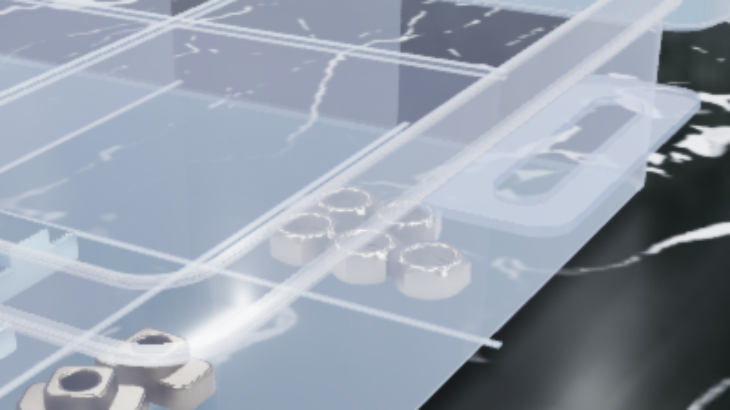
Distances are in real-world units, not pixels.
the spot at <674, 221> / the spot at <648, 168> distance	0.8 in
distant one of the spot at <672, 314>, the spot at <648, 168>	The spot at <648, 168>
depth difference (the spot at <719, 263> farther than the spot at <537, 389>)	1.2 in
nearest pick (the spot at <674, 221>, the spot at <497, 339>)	The spot at <497, 339>
